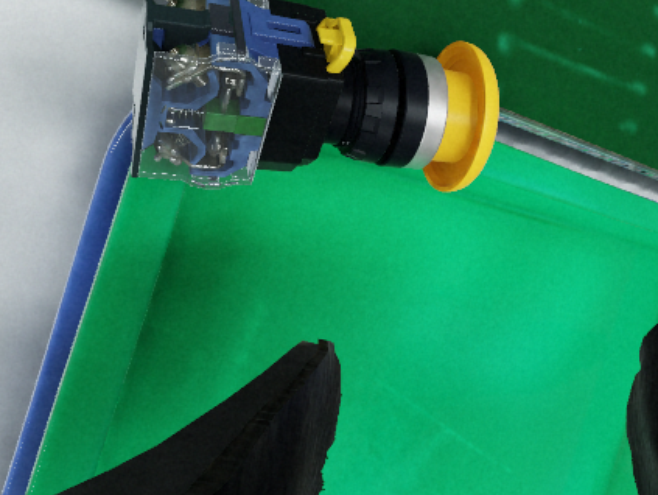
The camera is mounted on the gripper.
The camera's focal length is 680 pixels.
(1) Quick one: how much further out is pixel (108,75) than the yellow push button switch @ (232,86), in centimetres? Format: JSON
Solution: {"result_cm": 8.1}
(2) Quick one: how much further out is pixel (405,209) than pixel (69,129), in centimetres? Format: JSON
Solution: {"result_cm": 3.4}
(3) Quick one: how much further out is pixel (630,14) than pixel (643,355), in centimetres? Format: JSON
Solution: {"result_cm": 11.6}
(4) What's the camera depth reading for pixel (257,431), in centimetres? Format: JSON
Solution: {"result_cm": 8.2}
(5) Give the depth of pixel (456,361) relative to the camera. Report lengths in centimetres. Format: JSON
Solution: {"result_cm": 28.5}
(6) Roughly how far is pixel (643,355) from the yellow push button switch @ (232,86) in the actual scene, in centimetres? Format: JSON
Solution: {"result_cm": 8.9}
